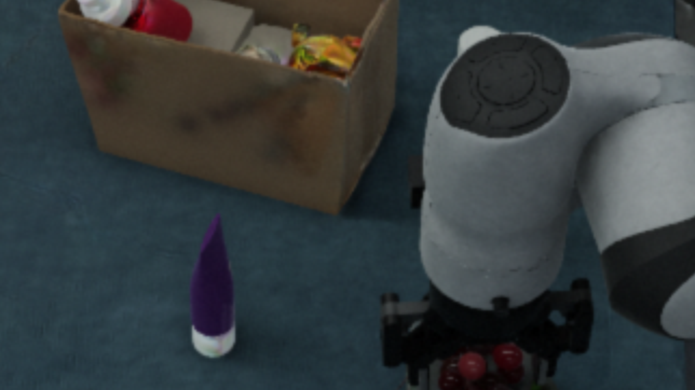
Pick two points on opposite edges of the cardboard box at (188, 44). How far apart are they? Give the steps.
Real span ~ 28.6 cm
Opposite edges: (58, 9), (394, 100)
Span in pixels = sqrt((394 - 58)**2 + (100 - 9)**2) = 348 px
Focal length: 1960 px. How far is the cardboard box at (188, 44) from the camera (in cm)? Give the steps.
Depth = focal length * real span / span in pixels = 1960 * 28.6 / 348 = 161.1 cm
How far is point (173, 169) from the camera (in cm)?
160.1
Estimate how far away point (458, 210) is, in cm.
112.2
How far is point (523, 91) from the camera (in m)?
1.068
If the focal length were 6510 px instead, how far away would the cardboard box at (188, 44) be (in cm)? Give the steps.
Depth = focal length * real span / span in pixels = 6510 * 28.6 / 348 = 535.0 cm
